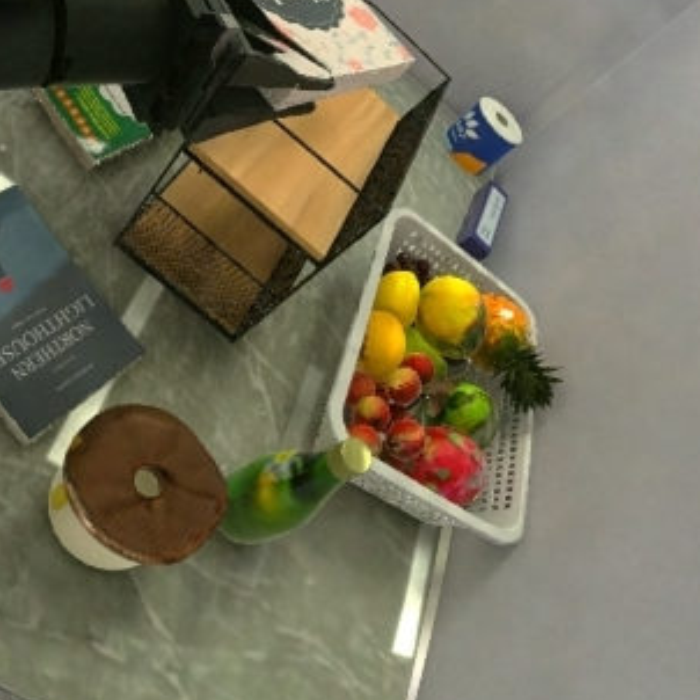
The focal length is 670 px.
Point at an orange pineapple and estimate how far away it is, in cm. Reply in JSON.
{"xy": [531, 385], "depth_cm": 70.2}
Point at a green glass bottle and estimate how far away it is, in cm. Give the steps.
Position in the image: (256, 511)
Edge pixels: (257, 456), (294, 530)
Span in the image = √((294 - 257)² + (530 - 456)²) = 83 px
True span ≈ 6.8 cm
Depth = focal length · true span / span in the image = 670 · 6.8 / 83 = 54.9 cm
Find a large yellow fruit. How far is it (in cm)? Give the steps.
Position in the image: (448, 304)
Edge pixels: (450, 276), (450, 356)
Span in the image = 356 - 276 = 80 px
True span ≈ 8.9 cm
Depth = focal length · true span / span in the image = 670 · 8.9 / 80 = 74.5 cm
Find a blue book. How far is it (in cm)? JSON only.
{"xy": [19, 270], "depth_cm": 55.7}
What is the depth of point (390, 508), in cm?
69.0
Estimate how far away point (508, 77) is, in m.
1.184
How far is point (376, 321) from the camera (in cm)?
69.6
